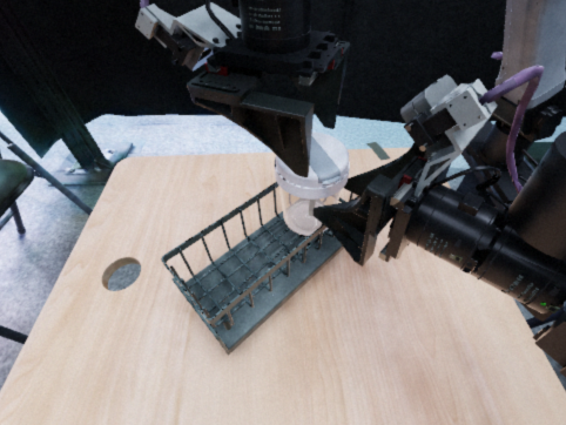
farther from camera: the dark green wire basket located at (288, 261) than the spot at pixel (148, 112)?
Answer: Nope.
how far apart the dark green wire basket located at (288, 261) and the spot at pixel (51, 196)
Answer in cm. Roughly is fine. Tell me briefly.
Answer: They're about 147 cm apart.
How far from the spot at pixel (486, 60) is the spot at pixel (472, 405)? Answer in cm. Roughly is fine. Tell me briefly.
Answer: I get 129 cm.
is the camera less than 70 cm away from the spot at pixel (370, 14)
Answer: Nope.
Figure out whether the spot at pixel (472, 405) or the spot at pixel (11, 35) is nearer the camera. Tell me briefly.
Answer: I'd say the spot at pixel (472, 405).
